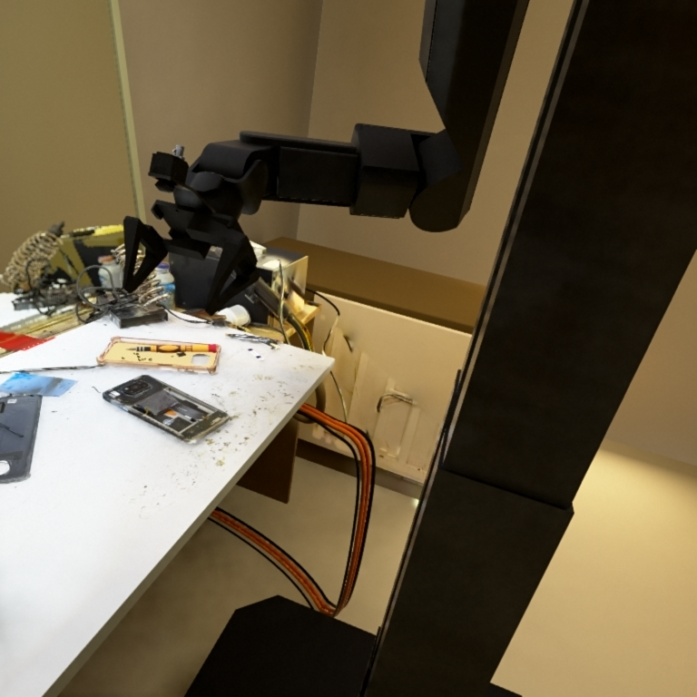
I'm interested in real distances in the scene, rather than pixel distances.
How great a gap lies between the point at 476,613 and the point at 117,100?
1.01m

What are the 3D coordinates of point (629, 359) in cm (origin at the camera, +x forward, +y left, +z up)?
(21.3, -13.0, -0.5)

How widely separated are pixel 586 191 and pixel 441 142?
0.48m

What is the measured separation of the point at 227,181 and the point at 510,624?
487mm

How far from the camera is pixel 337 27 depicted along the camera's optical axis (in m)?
1.88

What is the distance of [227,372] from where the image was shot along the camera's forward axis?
0.74 m

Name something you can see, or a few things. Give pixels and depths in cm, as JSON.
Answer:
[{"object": "disassembled phone", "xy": [176, 420], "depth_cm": 60.6}, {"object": "clear phone case", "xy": [157, 363], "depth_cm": 71.0}, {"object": "gray phone back cover", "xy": [27, 419], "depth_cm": 56.3}]

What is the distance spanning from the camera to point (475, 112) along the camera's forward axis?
519 millimetres

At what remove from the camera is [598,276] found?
20.4 cm

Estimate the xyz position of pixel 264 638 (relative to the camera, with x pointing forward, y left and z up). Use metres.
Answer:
(0.846, 0.154, -0.533)

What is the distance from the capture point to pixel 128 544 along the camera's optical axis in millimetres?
433

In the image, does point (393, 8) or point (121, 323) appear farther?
point (393, 8)

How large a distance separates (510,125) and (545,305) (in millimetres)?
1893

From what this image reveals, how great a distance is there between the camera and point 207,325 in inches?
34.98

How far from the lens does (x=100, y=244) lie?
0.89m

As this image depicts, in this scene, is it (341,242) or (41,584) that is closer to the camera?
(41,584)

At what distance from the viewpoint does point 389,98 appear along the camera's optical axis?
1.91 m

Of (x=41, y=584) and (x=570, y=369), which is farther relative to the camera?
(x=41, y=584)
